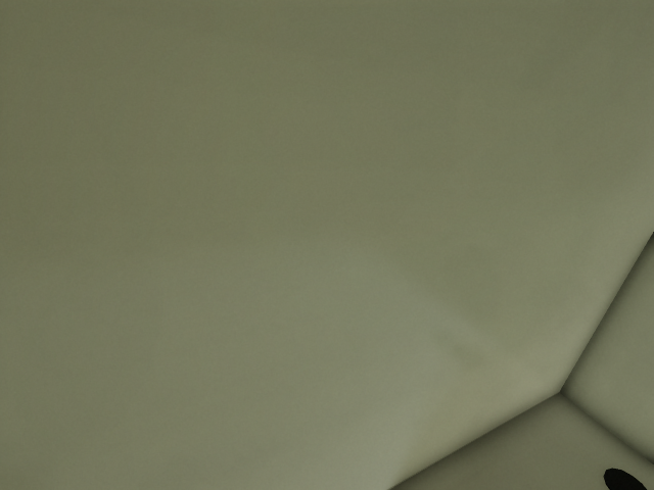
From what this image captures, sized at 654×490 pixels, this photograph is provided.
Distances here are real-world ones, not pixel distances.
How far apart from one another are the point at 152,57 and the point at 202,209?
0.03m

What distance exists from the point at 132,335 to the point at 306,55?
0.205ft

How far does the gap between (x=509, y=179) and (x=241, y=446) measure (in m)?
0.11

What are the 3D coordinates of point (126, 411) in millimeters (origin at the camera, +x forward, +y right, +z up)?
(98, -43, -36)

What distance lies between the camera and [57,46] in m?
0.06

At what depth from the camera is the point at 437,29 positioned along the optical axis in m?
0.10

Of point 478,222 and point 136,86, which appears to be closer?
point 136,86

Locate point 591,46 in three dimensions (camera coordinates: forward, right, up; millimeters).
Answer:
(132, 77, 58)

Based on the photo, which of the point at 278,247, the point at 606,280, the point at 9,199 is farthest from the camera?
the point at 606,280

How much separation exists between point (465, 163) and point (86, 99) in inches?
3.69

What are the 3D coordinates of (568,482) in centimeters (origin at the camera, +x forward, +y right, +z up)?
(23.8, 12.6, -12.4)

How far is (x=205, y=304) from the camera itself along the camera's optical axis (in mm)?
96

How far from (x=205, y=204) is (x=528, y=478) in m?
0.23

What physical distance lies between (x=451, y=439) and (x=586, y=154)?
0.15 meters

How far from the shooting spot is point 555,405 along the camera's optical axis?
0.953 ft

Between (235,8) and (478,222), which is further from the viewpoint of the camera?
(478,222)

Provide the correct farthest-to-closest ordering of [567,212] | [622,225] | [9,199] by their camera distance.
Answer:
[622,225] > [567,212] > [9,199]

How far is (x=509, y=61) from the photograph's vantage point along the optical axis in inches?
4.53

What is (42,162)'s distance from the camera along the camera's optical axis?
6.6 centimetres

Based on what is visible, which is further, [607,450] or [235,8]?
[607,450]

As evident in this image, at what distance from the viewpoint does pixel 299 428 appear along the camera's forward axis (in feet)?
0.46

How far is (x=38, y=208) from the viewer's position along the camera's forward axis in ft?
0.23

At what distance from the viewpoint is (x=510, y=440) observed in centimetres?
25.5
